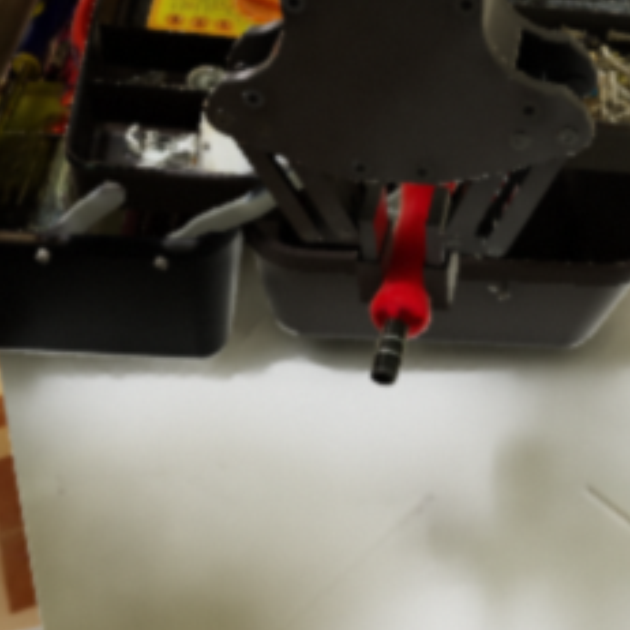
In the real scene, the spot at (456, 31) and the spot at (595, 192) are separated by 13.0 inches, point to point.
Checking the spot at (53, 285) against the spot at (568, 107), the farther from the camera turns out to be the spot at (53, 285).
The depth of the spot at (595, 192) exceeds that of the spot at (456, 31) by 12.1 inches.
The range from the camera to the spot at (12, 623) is 47.7 inches.
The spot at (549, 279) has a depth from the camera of 16.3 inches.
